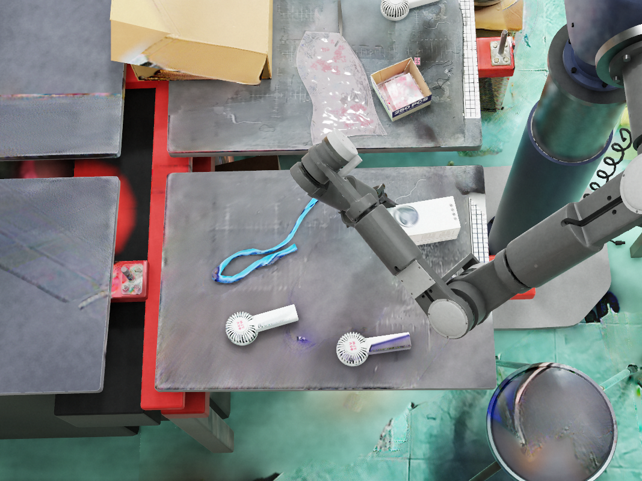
**Question:** Let me check the distance from the blue strap near x=266, y=259 to the stool near x=548, y=442.
[A] 0.79 metres
[B] 1.73 metres
**Answer:** A

**Question:** Give me the depth of the white fan near x=263, y=320.
[A] 0.44 metres
[B] 0.88 metres
[C] 1.78 metres
**Answer:** C

**Question:** Let me know the depth of the spot at x=47, y=172.
[A] 2.11 metres
[B] 4.56 metres
**Answer:** A

**Question:** The blue strap near x=266, y=259 — depth?
[A] 0.90 metres
[B] 1.85 metres
**Answer:** B

**Question:** The stool near x=548, y=442: more than 3.1 metres from the lens or not?
[A] Yes
[B] No
**Answer:** B

**Question:** closer one? the spot at x=502, y=203 / the spot at x=125, y=186
[A] the spot at x=125, y=186
[B] the spot at x=502, y=203
**Answer:** A

**Question:** Camera distance of the spot at x=89, y=36?
[A] 2.05 metres
[B] 0.77 metres
[C] 0.48 metres
[D] 1.26 metres
**Answer:** A

**Question:** Distance of the spot at x=125, y=186 relative to the white fan near x=263, y=320?
[A] 0.48 metres
[B] 0.89 metres
[C] 0.26 metres
[D] 1.64 metres
**Answer:** A

